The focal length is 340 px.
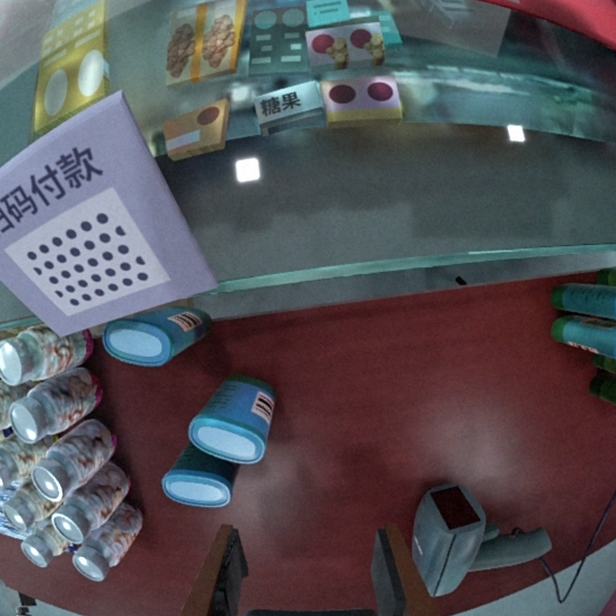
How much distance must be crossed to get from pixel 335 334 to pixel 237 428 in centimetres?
10.0

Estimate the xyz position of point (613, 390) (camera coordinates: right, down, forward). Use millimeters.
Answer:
(265, 70, 206)

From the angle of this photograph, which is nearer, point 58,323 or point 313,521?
point 58,323

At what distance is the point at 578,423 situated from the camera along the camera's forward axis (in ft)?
0.80

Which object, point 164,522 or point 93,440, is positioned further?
point 164,522

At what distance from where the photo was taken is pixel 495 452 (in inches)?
9.55

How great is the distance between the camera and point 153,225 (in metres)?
0.11

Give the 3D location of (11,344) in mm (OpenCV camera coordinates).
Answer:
(-175, 21, 147)

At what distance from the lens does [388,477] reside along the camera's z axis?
243 mm

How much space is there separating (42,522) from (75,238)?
0.900 ft

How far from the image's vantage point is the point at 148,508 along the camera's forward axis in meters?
0.25

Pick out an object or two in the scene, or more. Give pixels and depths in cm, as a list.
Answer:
- jar (60,394): 18.1 cm
- payment code sign (110,244): 10.6 cm
- grey barcode scanner (446,526): 19.2 cm
- blue mint tin (575,297): 19.8 cm

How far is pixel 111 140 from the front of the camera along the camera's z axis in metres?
0.08

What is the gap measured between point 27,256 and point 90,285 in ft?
0.10

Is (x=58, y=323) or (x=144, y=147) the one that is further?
(x=58, y=323)

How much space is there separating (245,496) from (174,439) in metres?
0.07

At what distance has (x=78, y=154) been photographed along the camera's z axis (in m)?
0.08

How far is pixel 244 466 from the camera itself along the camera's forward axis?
9.48 inches
